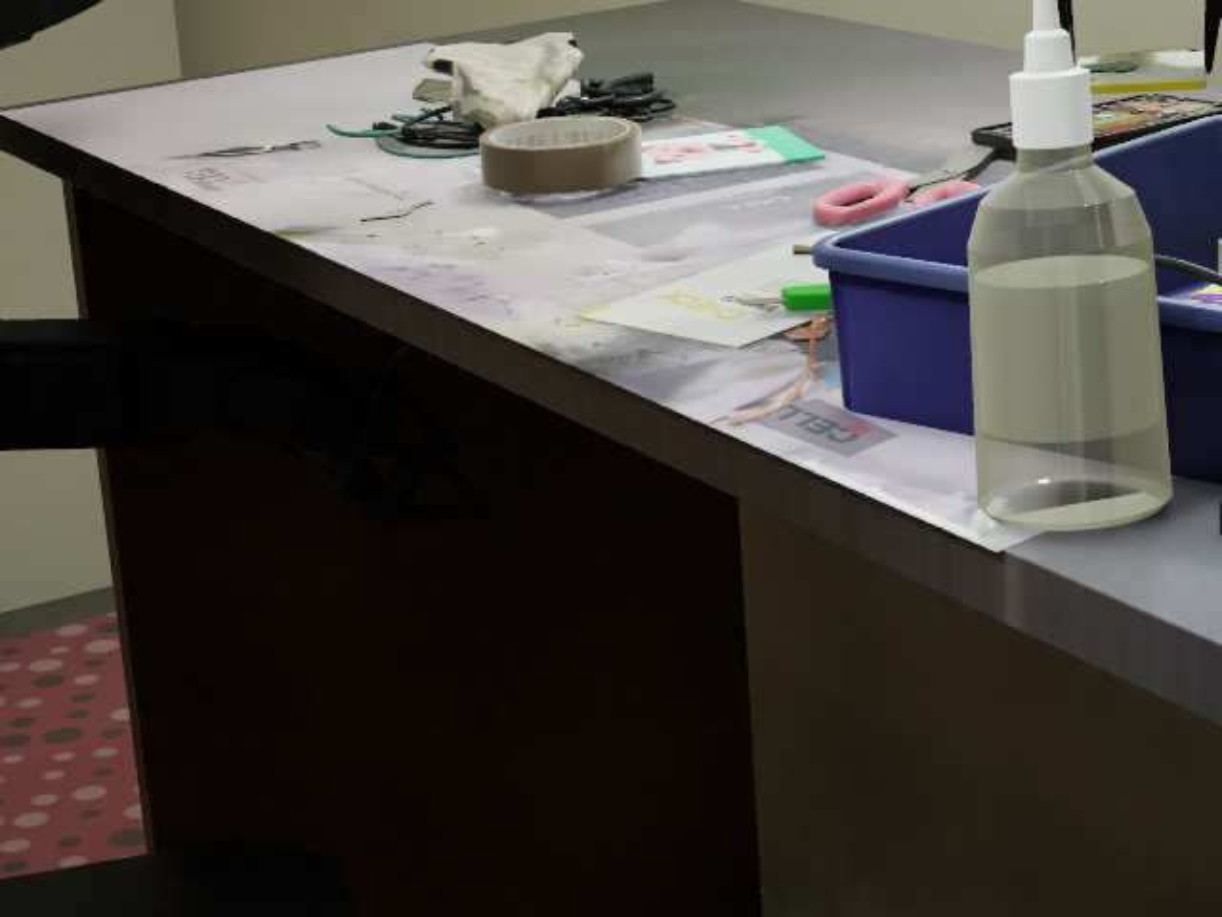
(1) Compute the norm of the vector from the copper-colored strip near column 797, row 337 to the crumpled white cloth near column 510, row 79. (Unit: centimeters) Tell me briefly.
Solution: Roughly 54cm in a straight line.
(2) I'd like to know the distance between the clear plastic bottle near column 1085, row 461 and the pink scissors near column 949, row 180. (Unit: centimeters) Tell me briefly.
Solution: About 59cm.
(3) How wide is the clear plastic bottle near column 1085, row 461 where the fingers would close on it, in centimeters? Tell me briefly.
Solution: Maybe 7cm.
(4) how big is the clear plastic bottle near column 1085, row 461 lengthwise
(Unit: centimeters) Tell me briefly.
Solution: 14cm.
